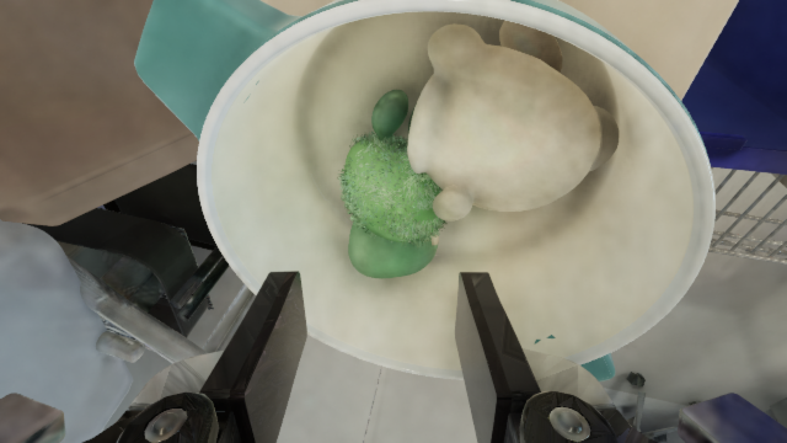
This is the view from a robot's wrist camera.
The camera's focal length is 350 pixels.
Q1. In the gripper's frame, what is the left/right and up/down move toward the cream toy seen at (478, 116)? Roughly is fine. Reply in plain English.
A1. The alignment correction needed for the cream toy seen at (478, 116) in the gripper's own frame is 3 cm to the right and 4 cm up.

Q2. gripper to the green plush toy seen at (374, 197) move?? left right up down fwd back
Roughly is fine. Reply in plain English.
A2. Go 0 cm to the left, 2 cm up and 4 cm forward.

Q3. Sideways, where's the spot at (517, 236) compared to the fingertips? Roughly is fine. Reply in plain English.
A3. Probably 6 cm to the right.

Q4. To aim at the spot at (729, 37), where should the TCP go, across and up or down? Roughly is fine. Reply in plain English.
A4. Just 25 cm to the right and 8 cm up.

